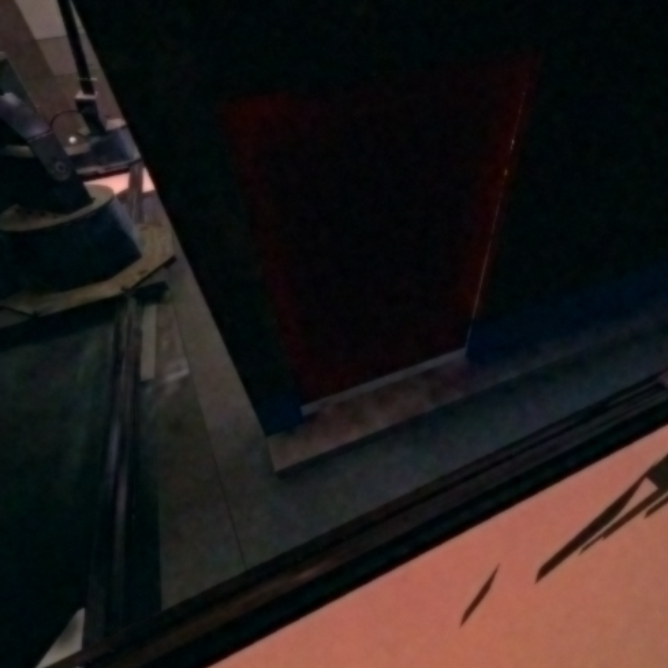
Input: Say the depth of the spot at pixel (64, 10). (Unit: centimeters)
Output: Maybe 65.7 cm.
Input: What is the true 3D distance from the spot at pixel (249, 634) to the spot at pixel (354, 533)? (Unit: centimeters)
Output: I get 7.8 cm.
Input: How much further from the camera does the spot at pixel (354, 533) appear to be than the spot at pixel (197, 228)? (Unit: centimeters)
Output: The spot at pixel (354, 533) sits 6.1 cm further back.
